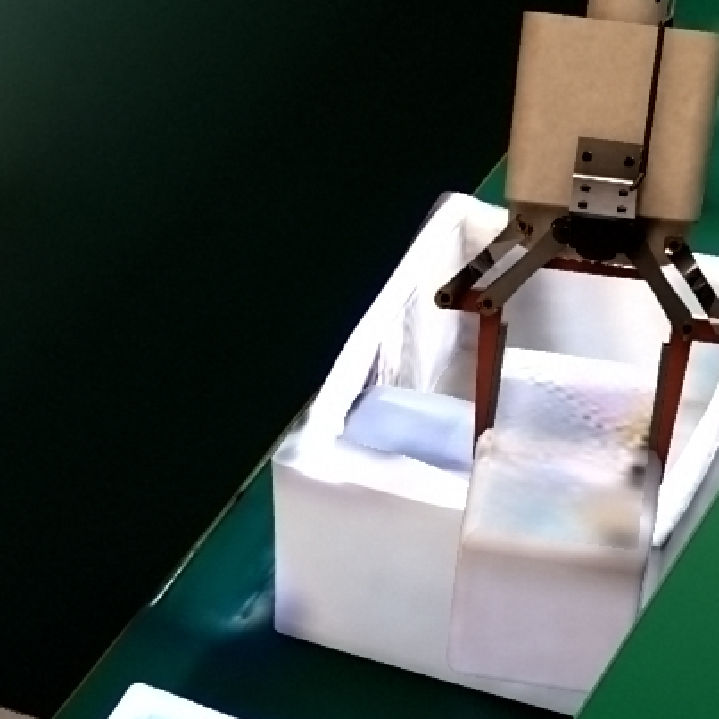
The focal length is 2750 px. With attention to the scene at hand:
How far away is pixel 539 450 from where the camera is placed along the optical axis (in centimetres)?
117.9

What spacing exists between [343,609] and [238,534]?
0.115m

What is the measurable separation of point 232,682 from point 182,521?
1276mm

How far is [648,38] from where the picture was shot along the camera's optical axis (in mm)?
1159

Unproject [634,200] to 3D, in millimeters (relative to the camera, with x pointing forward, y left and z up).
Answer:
(1147, -114, 66)

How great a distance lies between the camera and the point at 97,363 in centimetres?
291.8

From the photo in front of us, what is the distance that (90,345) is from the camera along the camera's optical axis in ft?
9.657

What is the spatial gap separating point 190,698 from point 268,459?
0.206 m

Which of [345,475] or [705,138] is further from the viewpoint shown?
[345,475]

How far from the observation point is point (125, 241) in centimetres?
310.6

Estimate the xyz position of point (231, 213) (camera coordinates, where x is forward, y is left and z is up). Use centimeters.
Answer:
(316.3, 14.8, 16.9)

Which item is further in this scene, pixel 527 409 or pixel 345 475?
pixel 345 475

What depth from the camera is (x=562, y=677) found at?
1165 millimetres

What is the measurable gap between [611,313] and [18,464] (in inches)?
50.67

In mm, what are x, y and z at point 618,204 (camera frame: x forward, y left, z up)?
(1143, -107, 64)

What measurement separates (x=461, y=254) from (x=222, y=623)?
275mm

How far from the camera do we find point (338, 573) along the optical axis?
1433 mm

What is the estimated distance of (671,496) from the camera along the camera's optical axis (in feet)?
4.572

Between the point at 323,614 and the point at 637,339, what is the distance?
0.273 meters

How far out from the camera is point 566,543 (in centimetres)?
113.0
